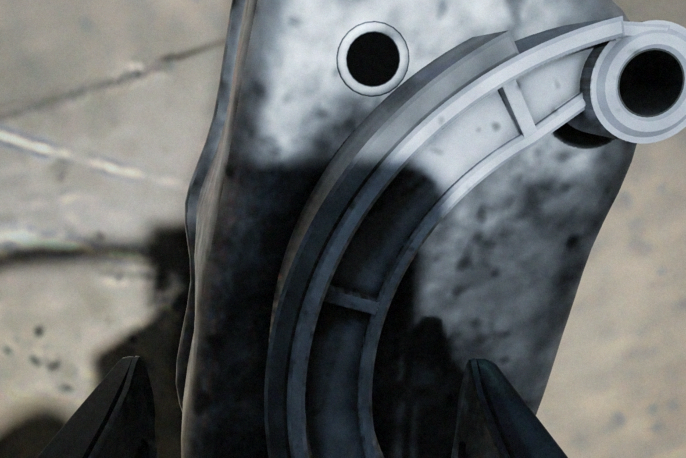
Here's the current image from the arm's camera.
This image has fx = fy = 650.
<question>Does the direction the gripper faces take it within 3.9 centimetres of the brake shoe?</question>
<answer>yep</answer>
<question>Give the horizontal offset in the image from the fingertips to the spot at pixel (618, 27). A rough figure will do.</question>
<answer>right: 5 centimetres</answer>
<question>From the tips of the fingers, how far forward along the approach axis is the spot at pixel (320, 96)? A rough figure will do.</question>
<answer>about 5 centimetres</answer>
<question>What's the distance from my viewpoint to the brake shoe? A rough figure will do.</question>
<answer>about 11 centimetres</answer>
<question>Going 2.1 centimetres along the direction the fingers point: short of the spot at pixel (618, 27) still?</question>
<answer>yep</answer>
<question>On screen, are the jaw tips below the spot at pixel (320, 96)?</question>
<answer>yep</answer>
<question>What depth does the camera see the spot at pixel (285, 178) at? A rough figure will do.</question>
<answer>about 13 centimetres</answer>
